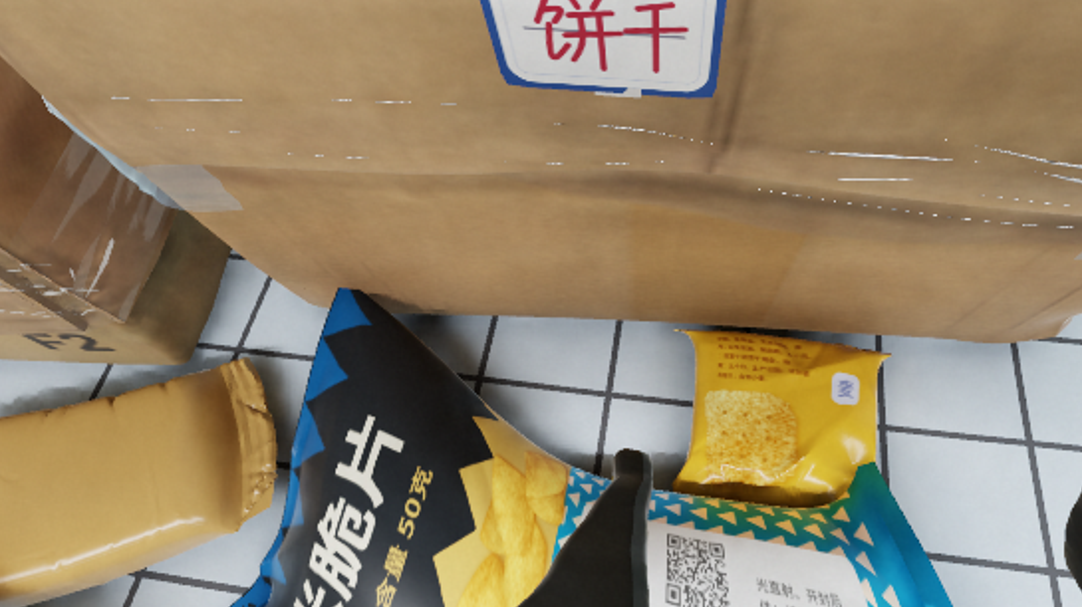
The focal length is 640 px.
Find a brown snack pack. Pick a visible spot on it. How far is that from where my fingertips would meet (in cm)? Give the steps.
Where the fingertips would meet: pixel (860, 504), depth ≈ 11.5 cm
Brown snack pack: pixel (209, 467), depth ≈ 20.5 cm
Ahead = object depth - fingertip depth = 20.5 - 11.5 = 9.0 cm
Right of the fingertips ≈ -16.9 cm
Down from the fingertips ≈ 2.0 cm
Straight-line distance = √(ahead² + right² + down²) = √(9.0² + (-16.9)² + 2.0²) = 19.3 cm
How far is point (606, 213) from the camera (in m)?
0.170
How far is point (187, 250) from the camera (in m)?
0.241
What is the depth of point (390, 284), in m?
0.223
